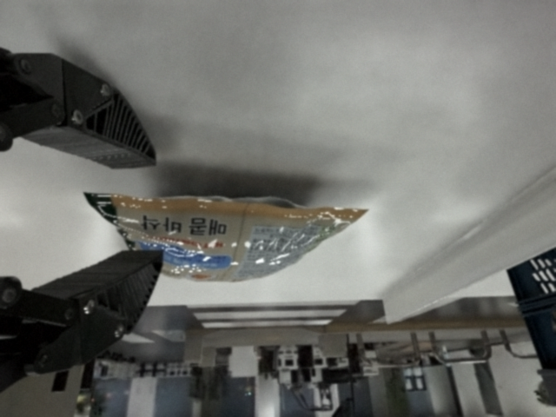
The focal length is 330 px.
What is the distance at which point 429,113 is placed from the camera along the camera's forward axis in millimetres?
180

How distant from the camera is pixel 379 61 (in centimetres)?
14.8

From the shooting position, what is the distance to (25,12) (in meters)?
0.123

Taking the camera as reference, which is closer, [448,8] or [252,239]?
[448,8]

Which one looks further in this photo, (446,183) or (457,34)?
(446,183)

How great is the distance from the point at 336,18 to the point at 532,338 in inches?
14.05

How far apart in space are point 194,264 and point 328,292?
1.197 feet

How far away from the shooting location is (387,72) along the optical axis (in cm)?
15.4

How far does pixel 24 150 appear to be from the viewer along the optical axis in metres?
0.194

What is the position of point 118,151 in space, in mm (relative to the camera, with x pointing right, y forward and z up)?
(-75, 156, 27)

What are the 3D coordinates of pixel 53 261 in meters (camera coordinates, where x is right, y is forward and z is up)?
(-0.248, 0.366, -0.059)

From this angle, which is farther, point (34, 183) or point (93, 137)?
point (34, 183)

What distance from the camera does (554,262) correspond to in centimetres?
30.5

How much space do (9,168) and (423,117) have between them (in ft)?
0.827

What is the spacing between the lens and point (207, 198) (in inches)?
8.59

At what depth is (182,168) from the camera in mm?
216

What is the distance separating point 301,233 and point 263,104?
3.63 inches
